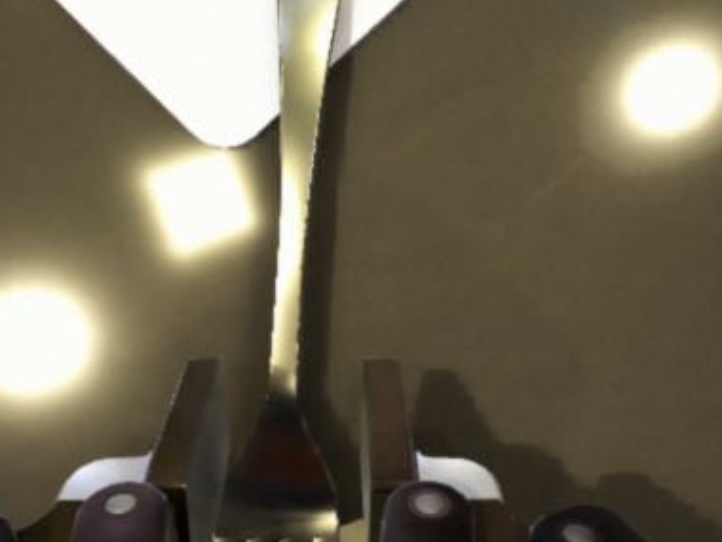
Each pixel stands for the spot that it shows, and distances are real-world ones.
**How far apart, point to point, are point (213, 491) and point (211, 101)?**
Around 9.6 cm.

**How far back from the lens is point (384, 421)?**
The camera is 12.6 cm from point (384, 421).

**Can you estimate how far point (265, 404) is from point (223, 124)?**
Straight line: 6.7 cm.

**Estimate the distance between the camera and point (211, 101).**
The camera is 18.7 cm from point (211, 101).

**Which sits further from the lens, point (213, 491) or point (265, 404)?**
Point (265, 404) is the more distant one.

